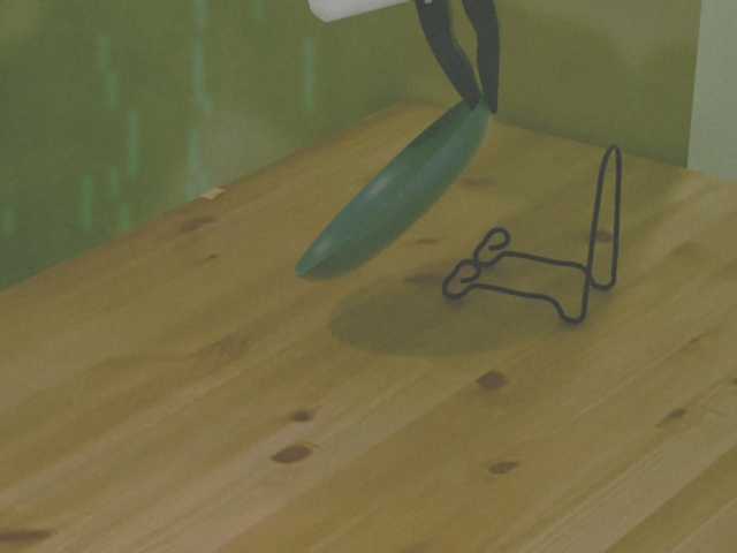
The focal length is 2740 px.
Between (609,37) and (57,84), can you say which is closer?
(609,37)

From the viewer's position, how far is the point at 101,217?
280.5cm

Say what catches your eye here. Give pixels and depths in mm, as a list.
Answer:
- oval plate (340, 250): 1925 mm
- black wire rack (445, 285): 2115 mm

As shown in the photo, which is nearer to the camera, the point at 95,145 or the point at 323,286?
the point at 323,286

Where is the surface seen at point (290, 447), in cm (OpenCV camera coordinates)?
(-5.3, 11.7, 187.0)

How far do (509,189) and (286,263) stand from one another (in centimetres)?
26.2

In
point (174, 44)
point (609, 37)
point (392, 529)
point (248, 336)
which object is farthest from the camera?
point (174, 44)

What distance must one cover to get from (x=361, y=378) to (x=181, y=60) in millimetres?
789

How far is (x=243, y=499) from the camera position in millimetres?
1797

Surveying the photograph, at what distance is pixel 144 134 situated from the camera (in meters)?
2.74

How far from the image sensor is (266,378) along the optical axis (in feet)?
6.47

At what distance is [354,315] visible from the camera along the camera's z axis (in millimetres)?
2084

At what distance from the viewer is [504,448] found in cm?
188.2

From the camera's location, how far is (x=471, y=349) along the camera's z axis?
2.03 m

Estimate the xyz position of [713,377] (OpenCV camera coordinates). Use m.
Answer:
(0.253, 0.074, 2.006)

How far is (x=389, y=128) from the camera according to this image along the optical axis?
2479mm

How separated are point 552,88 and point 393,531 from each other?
0.82m

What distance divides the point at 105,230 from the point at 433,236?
655 mm
